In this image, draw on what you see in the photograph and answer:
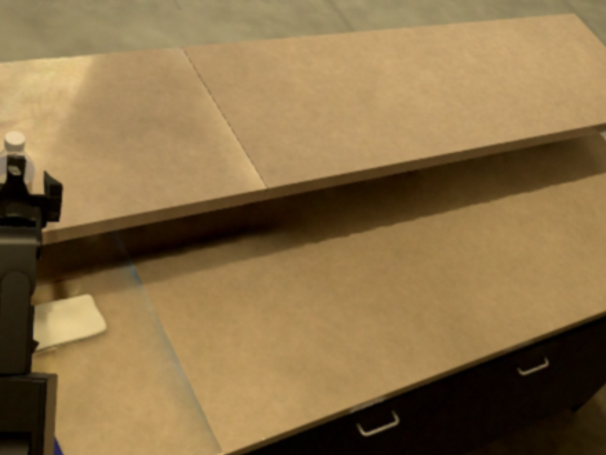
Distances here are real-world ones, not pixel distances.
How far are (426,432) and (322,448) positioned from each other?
1.405 feet

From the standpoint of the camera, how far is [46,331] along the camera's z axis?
167.3cm

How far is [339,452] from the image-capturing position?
6.521ft

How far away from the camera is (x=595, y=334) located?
7.465 ft

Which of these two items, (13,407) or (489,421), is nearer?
(13,407)

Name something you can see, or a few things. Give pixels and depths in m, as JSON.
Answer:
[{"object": "white cloth", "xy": [57, 328], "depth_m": 1.684}]

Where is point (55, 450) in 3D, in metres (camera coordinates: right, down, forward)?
(-0.437, 0.394, 1.534)

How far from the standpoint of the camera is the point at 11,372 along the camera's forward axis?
4.106 feet

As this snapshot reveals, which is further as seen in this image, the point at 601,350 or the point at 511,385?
the point at 601,350

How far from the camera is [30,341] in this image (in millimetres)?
1272

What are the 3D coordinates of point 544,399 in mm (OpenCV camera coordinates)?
(743, 527, 2601)

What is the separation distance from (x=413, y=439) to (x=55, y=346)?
0.993 meters

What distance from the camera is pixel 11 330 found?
1254 millimetres

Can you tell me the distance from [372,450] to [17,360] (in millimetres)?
1093

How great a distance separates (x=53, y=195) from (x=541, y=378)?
5.004 feet

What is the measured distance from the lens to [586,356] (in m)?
2.422

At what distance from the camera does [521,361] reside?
2.131 metres

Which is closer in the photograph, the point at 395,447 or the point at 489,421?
the point at 395,447
